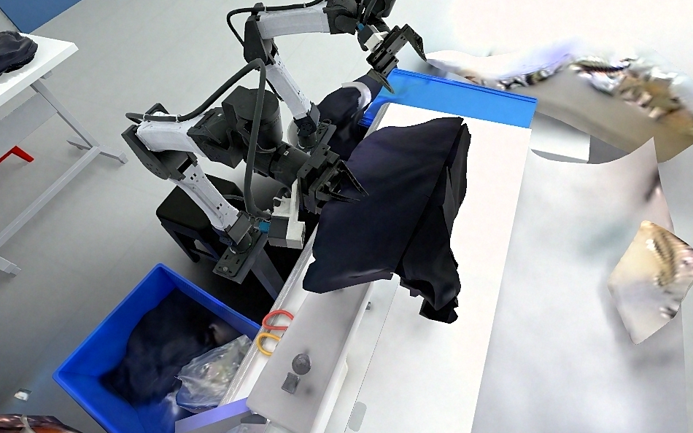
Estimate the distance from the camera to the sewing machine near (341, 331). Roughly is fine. 0.6 metres
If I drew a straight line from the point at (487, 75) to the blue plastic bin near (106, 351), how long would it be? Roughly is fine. 2.1 metres
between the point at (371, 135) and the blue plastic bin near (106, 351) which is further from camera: the blue plastic bin near (106, 351)
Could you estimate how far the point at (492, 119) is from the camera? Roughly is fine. 1.3 metres
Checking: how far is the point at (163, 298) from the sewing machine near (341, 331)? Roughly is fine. 1.2 metres
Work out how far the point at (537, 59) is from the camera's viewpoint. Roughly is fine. 1.7 metres
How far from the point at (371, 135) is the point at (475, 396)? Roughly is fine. 0.6 metres
